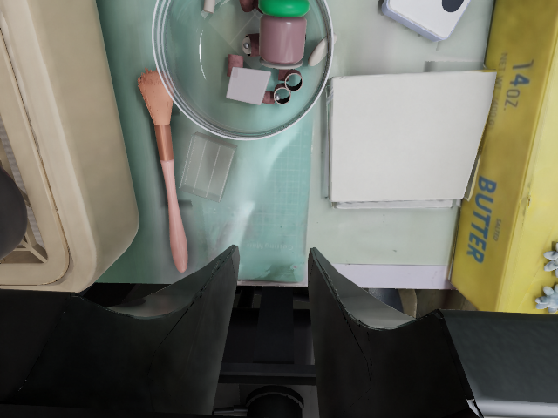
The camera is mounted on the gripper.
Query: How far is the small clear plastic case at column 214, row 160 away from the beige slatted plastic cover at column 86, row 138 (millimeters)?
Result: 93 mm.
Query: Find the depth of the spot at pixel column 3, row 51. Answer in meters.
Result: 0.179 m.
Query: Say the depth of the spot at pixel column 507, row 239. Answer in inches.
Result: 9.2 in.
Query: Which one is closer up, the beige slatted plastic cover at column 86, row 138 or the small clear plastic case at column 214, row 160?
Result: The beige slatted plastic cover.
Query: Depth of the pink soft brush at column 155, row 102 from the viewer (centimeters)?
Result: 24.5 cm.
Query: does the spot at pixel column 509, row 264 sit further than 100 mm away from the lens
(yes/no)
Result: Yes.
